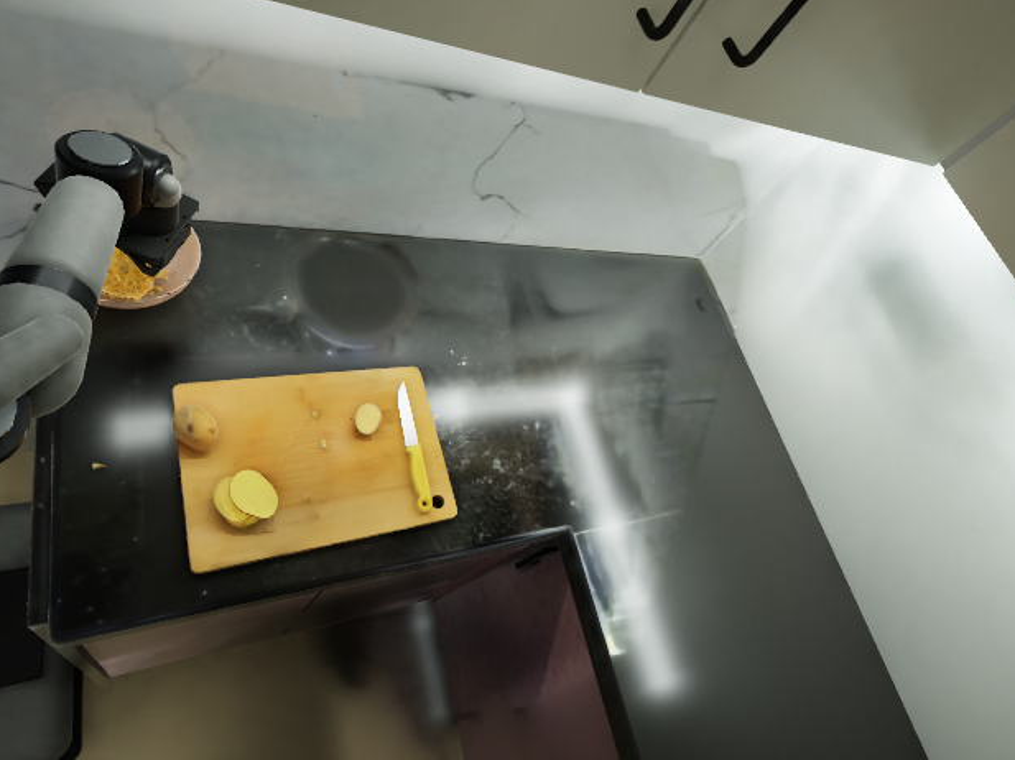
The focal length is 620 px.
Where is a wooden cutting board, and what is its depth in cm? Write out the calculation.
Position in the image: (318, 484)
Opposite edges: (181, 479), (442, 452)
Size in the image = sqrt((442 - 181)**2 + (479 - 452)**2) = 262 px
True size ~ 32.8 cm
Distance from the camera = focal length * true size / size in the image = 620 * 32.8 / 262 = 77.6 cm
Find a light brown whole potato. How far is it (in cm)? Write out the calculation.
Position in the image: (194, 426)
Opposite edges: (177, 410), (212, 445)
Size in the image = sqrt((212 - 177)**2 + (445 - 410)**2) = 49 px
True size ~ 6.0 cm
Distance from the camera = focal length * true size / size in the image = 620 * 6.0 / 49 = 75.9 cm
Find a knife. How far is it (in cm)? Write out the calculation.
Position in the image: (420, 487)
Opposite edges: (399, 385), (426, 511)
Size in the image = sqrt((426 - 399)**2 + (511 - 385)**2) = 129 px
True size ~ 19.2 cm
Distance from the camera = focal length * true size / size in the image = 620 * 19.2 / 129 = 92.3 cm
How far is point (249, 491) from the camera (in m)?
0.74
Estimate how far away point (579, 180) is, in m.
1.08
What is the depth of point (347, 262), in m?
1.00
